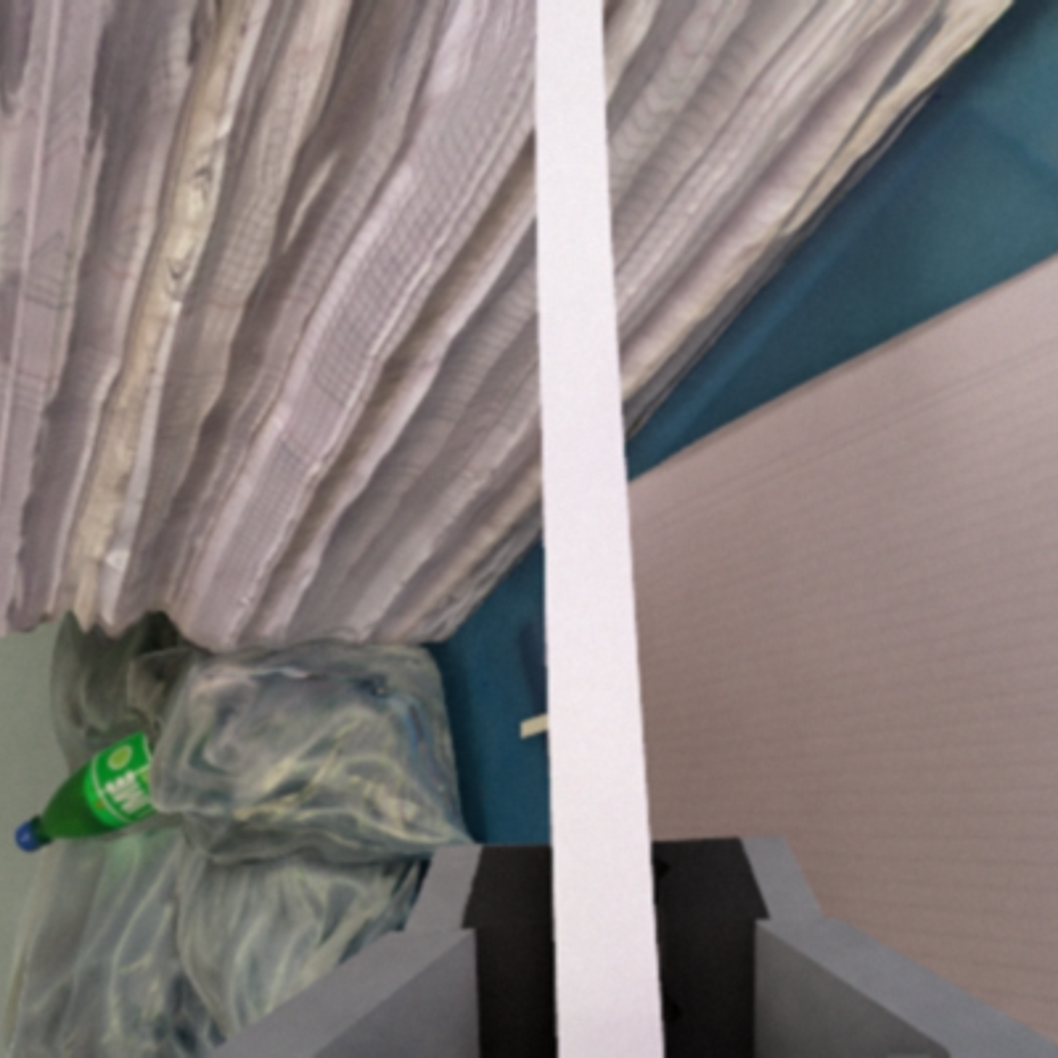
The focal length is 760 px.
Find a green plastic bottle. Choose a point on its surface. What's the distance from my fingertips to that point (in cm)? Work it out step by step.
Where the fingertips would meet: at (612, 893), depth ≈ 8.7 cm
Green plastic bottle: at (112, 784), depth ≈ 72.7 cm
Forward = object depth − fingertip depth = 72.7 − 8.7 = 64.0 cm
Right of the fingertips ≈ -47.7 cm
Down from the fingertips ≈ 20.1 cm
Straight-line distance = √(forward² + right² + down²) = √(64.0² + (-47.7)² + 20.1²) = 82.3 cm
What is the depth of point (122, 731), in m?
0.826
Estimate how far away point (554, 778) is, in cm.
6.6
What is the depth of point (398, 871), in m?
0.613
